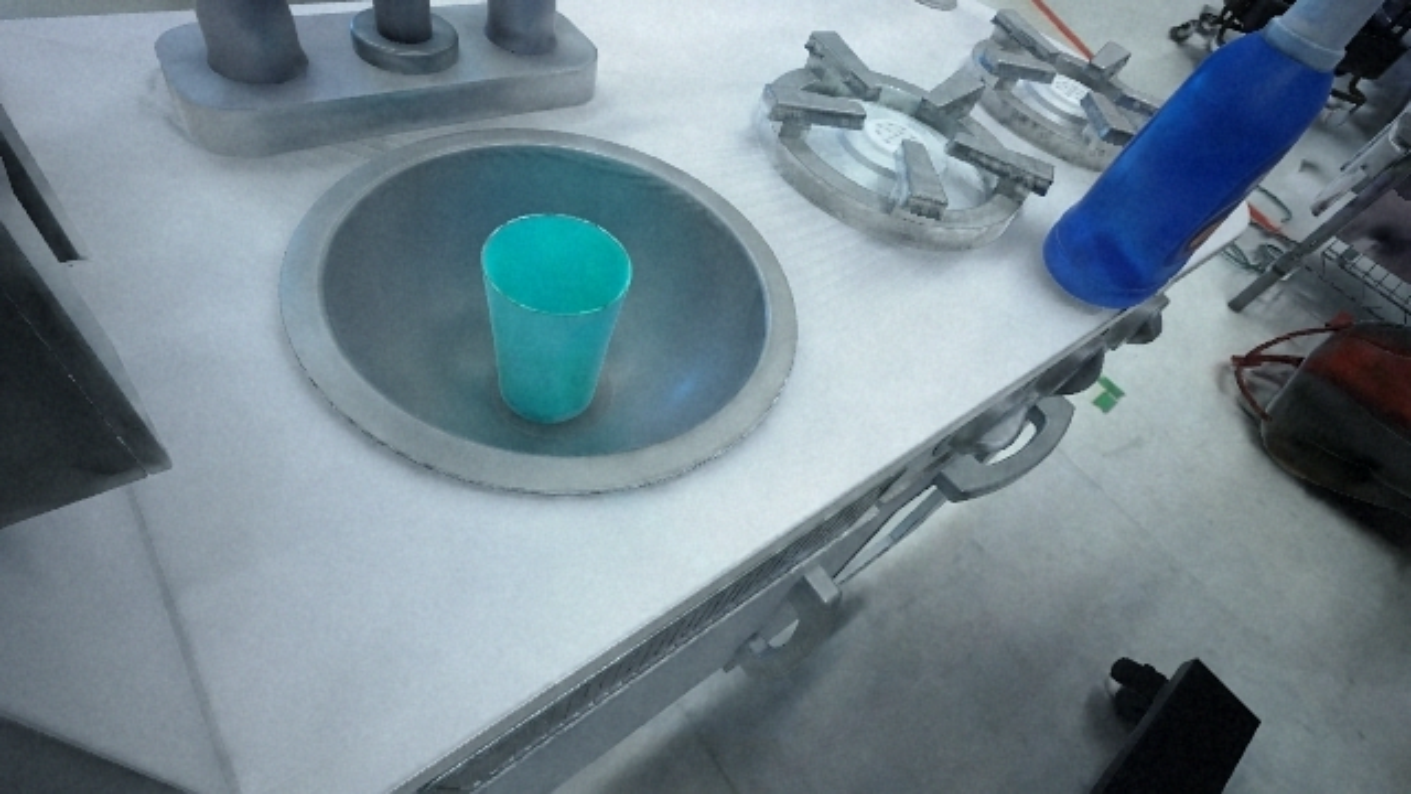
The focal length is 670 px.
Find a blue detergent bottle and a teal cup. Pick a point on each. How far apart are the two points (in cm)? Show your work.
Blue detergent bottle: pixel (1202, 124), depth ≈ 23.4 cm
Teal cup: pixel (558, 274), depth ≈ 25.2 cm
Offset across the image ≈ 23.5 cm
Depth offset = 25.2 − 23.4 = 1.8 cm
Distance = √(offset across the image² + depth offset²) = √(23.5² + 1.8²) = 23.6 cm
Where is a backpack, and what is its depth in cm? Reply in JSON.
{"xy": [1317, 440], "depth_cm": 89.9}
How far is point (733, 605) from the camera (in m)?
0.25
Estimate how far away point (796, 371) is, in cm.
22.5
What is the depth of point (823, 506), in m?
0.20
